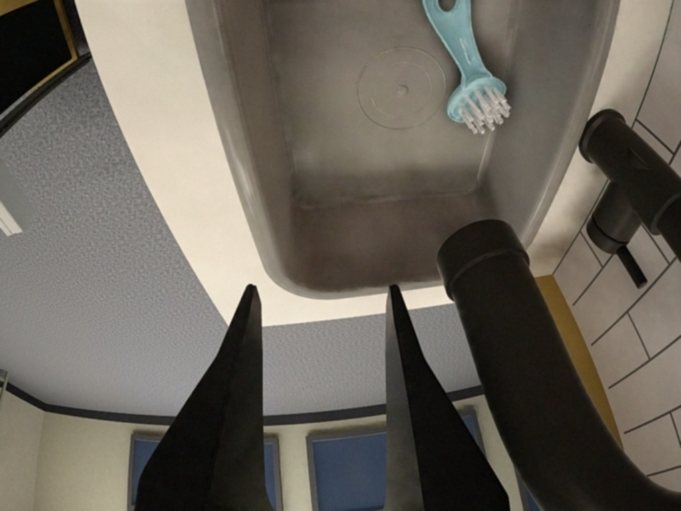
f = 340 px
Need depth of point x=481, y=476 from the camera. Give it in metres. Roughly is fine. roughly 0.07 metres
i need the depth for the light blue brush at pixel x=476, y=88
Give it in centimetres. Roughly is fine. roughly 17 centimetres
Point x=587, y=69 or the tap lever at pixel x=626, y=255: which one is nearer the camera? point x=587, y=69
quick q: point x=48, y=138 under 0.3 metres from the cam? no
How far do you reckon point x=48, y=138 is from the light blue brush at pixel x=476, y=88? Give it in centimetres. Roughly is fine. roughly 106 centimetres
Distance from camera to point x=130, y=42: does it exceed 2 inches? yes
